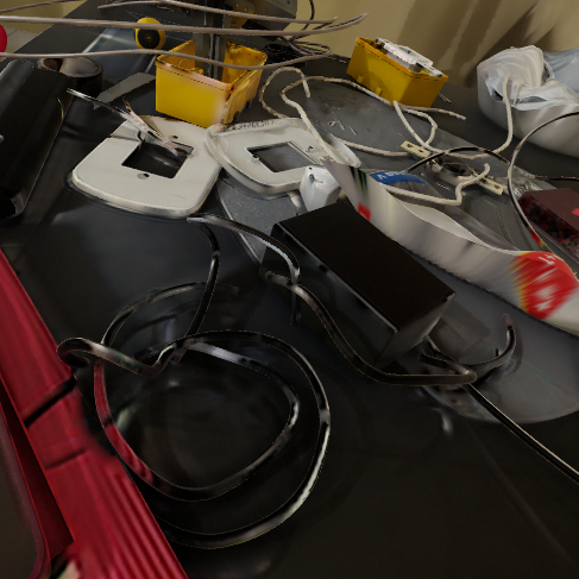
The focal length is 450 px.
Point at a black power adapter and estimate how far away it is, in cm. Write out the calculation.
Location: (363, 277)
Endpoints: (342, 362), (414, 257)
Apparent size = √((414 - 342)² + (362 - 257)²) = 127 px
True size ≈ 6.6 cm
Distance = focal length × true size / apparent size = 450 × 6.6 / 127 = 23.4 cm
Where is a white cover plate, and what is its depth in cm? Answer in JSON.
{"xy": [142, 187], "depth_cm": 28.6}
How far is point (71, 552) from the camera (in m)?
0.13
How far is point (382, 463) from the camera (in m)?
0.19
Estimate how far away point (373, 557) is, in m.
0.16
